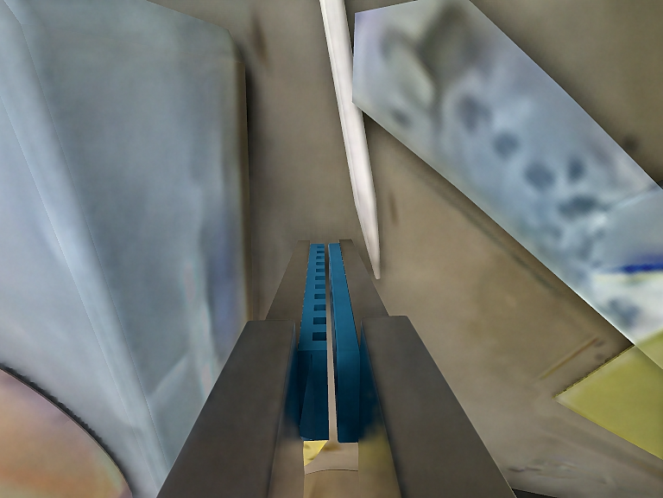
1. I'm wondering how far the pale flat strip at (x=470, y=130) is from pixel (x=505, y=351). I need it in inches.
around 2.7 inches
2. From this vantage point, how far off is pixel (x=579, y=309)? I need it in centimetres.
around 8.0 centimetres
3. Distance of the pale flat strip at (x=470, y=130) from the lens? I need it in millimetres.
around 62 millimetres
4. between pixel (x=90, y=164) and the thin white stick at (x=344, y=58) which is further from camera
the thin white stick at (x=344, y=58)
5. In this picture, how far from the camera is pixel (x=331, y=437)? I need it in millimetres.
around 132 millimetres
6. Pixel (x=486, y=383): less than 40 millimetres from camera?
no
